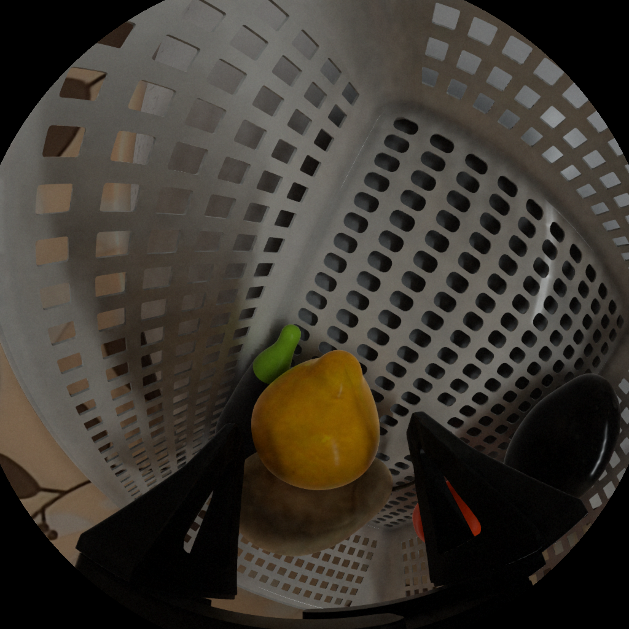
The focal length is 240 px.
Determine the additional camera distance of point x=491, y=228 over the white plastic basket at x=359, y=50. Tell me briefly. The gap is 3.7 cm.
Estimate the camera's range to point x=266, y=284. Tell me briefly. The camera is 9.3 cm from point x=266, y=284.
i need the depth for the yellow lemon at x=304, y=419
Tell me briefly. Roughly 7.0 cm from the viewpoint.
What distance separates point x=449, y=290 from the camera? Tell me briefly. It's about 8.6 cm away.
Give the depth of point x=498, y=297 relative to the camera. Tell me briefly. Estimated at 7.9 cm.
